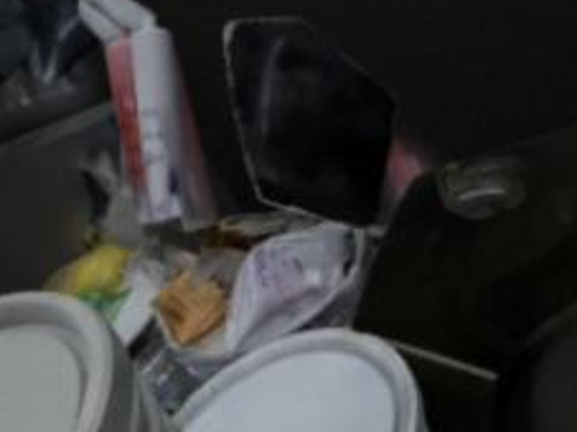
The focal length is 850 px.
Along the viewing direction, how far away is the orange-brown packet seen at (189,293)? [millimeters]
1092 mm
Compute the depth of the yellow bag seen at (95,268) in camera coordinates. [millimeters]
1282 mm
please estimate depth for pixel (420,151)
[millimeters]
1319 mm
